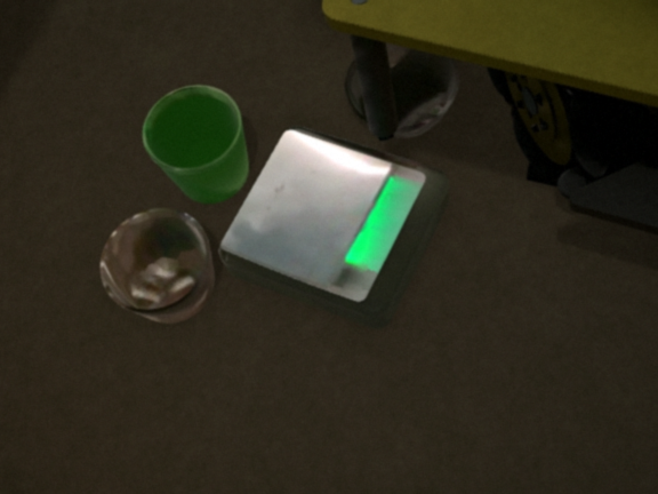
Input: Judging from the image, how far is the weighing scales at [369, 210] from the green cup at [214, 152]?
Output: Around 17.5 cm
Input: Judging from the image, how far is the clear round container at [160, 263] from point [640, 220]?
Output: Around 39.1 cm
Input: Judging from the image, how far is point [507, 42] from point [122, 242]?
Output: Around 39.1 cm
Input: Judging from the image, how far is point [646, 70] from point [590, 110]?
Output: Around 14.1 cm
